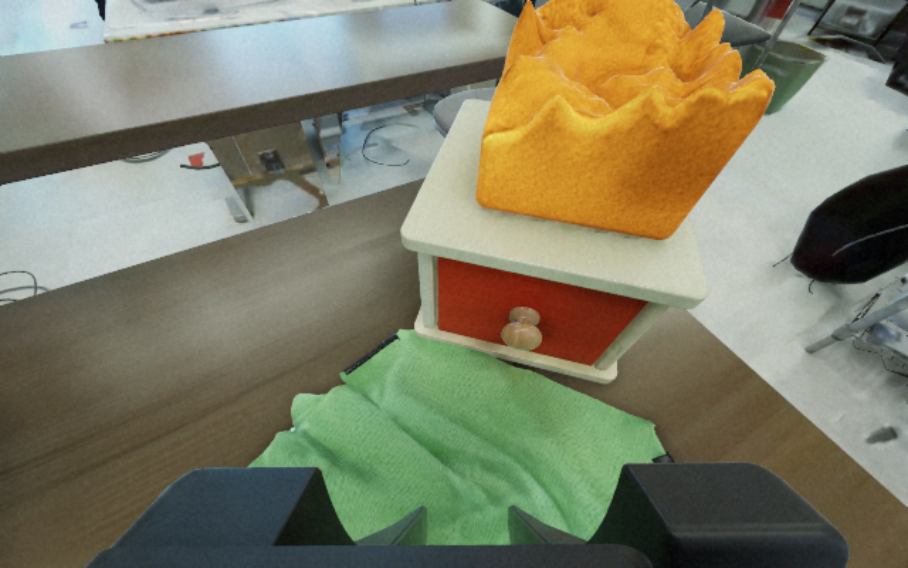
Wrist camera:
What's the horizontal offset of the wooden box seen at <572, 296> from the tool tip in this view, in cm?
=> 5.7 centimeters to the right
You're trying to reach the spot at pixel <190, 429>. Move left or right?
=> left
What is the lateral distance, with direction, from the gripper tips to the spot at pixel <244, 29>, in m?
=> 0.184 meters to the left
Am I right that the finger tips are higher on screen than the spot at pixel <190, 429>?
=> no
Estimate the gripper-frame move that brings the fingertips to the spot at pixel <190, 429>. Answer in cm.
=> 17.2 centimeters to the left, 1.9 centimeters down and 7.0 centimeters forward
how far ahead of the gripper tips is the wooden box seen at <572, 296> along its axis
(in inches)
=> 2.7 inches
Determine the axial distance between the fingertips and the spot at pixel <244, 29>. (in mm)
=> 227 millimeters
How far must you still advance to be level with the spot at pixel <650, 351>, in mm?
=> 128 millimeters
